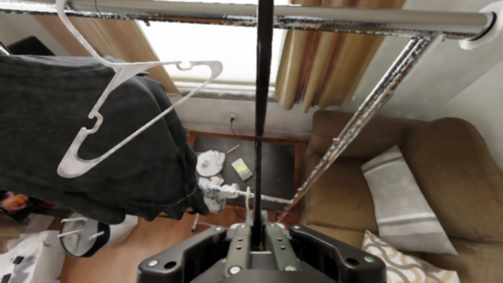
Q1. If I'm the end effector, what's the offset to the white hanger seen at 79,168 from my fingertips, in centimetres? Format: JSON Use signs: + is right and down and forward.
A1. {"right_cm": -33.6, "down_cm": -4.3, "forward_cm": 14.2}

